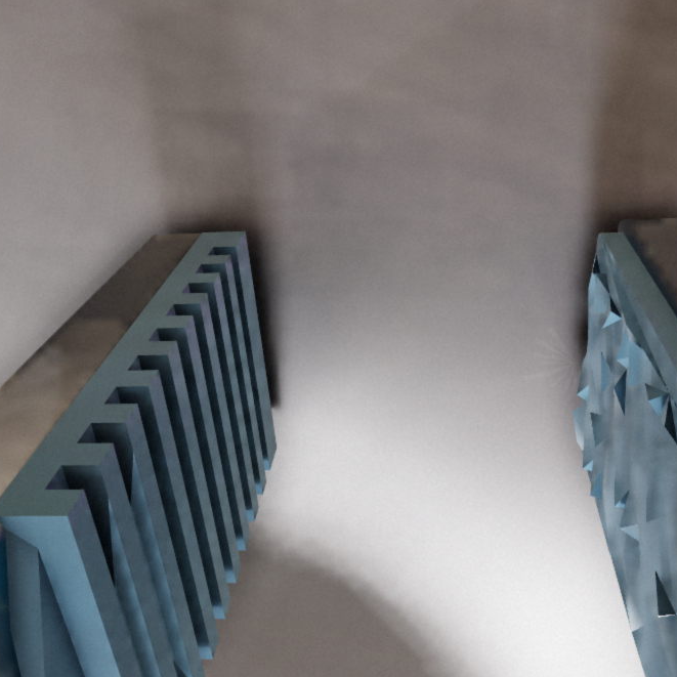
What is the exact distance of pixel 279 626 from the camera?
0.096 m

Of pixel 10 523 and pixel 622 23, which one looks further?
pixel 622 23

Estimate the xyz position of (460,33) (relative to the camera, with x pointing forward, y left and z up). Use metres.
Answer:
(0.070, -0.011, 0.027)

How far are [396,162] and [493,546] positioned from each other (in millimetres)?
45

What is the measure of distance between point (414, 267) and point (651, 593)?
0.039m

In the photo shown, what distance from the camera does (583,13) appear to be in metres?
0.069

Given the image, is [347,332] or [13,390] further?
[347,332]

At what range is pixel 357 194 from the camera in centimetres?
7.5

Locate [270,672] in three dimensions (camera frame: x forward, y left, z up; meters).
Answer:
(0.099, 0.009, -0.044)

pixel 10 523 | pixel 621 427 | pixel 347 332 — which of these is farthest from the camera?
pixel 347 332

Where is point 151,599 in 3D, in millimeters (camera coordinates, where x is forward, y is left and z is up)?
(46, 11, -16)

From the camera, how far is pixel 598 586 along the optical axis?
3.46 inches

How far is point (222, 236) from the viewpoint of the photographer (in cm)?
7.1

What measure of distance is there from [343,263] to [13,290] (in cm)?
3.4

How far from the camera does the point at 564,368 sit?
0.081 m

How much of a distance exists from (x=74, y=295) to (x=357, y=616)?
0.051 meters

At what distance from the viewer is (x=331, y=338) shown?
8.1cm

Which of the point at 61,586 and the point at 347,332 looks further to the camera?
the point at 347,332

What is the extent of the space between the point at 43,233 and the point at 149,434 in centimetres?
3.8

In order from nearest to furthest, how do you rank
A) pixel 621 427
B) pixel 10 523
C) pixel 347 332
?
pixel 10 523 → pixel 621 427 → pixel 347 332

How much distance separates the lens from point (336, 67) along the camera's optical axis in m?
0.072

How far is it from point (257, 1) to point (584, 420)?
0.048 meters

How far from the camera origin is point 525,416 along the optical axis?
8.3 cm
